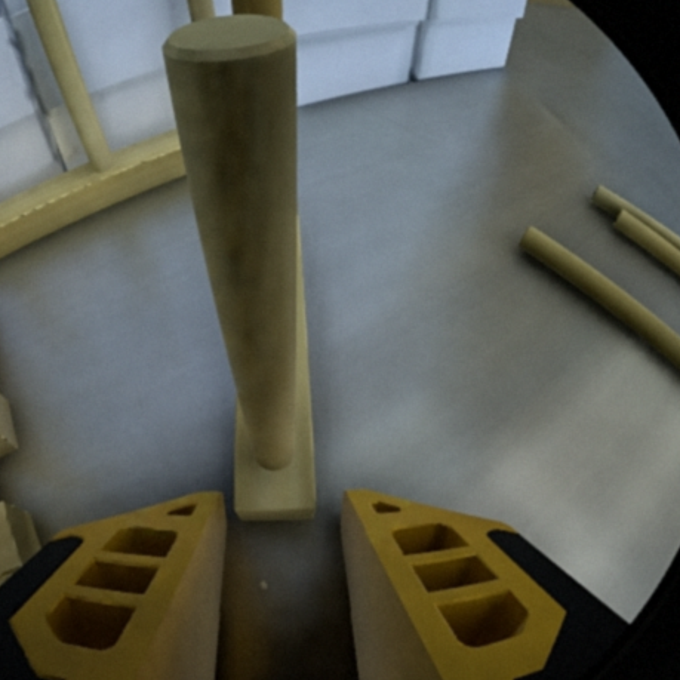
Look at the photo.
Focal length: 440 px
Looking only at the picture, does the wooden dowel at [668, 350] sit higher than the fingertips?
Yes.
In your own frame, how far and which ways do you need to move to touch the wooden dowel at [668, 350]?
Right: 13.6 cm / up: 2.3 cm / forward: 2.7 cm.
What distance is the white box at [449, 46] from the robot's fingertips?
26.0 cm.
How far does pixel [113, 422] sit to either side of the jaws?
Left: 4.5 cm.
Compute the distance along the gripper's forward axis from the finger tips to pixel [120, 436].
2.0 cm.
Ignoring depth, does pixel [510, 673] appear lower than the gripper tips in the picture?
Yes.
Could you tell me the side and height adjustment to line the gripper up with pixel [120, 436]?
Left: 4.3 cm / up: 0.4 cm.
